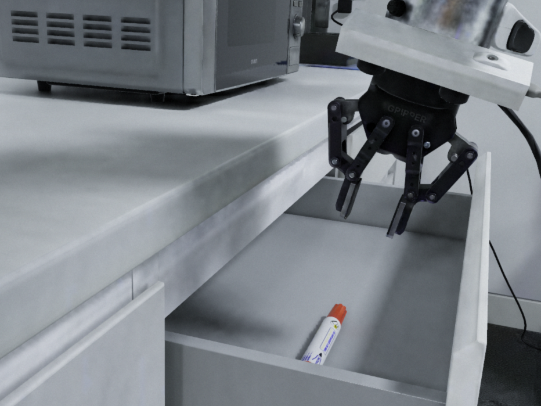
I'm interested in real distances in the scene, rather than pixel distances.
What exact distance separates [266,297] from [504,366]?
1490mm

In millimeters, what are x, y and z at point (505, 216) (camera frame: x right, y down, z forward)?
(793, 45, 2122)

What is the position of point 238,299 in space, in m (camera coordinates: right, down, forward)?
(-0.036, 0.107, 0.698)

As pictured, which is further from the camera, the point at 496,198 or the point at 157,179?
the point at 496,198

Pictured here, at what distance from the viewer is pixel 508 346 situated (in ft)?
6.788

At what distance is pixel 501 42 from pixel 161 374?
1.193 ft

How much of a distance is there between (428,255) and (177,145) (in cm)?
44.3

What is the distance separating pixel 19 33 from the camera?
2.533ft

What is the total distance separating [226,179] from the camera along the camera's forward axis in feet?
1.636

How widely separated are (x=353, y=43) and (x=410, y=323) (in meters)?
0.337

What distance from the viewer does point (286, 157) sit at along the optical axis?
2.121 ft

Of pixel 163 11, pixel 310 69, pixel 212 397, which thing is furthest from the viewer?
pixel 310 69

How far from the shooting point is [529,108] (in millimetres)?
2011

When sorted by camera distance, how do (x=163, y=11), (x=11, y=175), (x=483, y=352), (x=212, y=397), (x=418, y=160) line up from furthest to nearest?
(x=163, y=11)
(x=418, y=160)
(x=212, y=397)
(x=11, y=175)
(x=483, y=352)

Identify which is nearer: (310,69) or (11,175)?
(11,175)

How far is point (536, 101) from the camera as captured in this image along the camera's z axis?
6.559ft

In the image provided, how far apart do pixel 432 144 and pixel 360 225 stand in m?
0.445

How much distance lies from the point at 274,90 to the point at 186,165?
51.4cm

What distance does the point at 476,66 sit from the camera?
421mm

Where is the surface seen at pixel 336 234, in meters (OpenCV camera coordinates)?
(0.096, 0.046, 0.921)

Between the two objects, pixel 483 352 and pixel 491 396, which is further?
pixel 491 396

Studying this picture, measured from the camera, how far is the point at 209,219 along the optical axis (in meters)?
0.531

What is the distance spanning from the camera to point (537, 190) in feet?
6.782
